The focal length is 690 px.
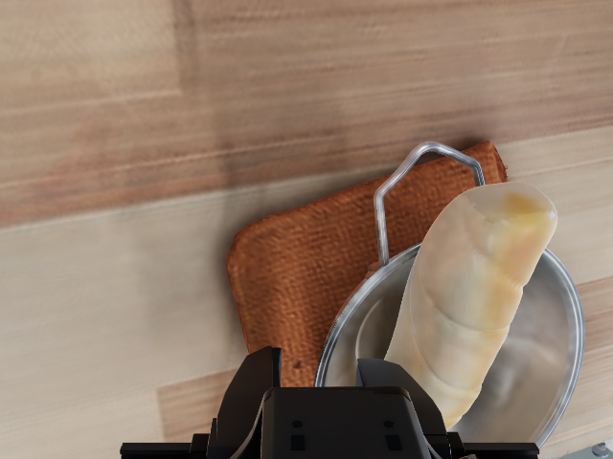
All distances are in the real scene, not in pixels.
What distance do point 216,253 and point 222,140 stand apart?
1.37 inches

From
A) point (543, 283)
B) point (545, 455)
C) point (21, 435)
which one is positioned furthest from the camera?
point (545, 455)

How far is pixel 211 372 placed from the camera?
0.220 m

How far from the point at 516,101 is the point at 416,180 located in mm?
48

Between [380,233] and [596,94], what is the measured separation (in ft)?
0.366

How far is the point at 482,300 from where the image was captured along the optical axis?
0.181 metres

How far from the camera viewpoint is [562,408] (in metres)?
0.231

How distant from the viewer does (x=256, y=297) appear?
21.1 centimetres

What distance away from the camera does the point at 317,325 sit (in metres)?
0.222

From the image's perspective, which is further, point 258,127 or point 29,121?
point 258,127

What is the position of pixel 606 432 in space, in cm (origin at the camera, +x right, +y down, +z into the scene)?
(12.7, 8.6, 29.6)

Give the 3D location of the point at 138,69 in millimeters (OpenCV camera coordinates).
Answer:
(-46, -44, 187)

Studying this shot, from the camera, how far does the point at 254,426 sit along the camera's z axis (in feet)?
0.434

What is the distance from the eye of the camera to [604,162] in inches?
10.09

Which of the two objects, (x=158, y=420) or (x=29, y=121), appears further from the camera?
(x=158, y=420)

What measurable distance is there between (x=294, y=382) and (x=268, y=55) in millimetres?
103

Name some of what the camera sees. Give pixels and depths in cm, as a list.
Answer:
- bread (493,253): 17.3 cm

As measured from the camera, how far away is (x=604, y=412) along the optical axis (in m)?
0.292
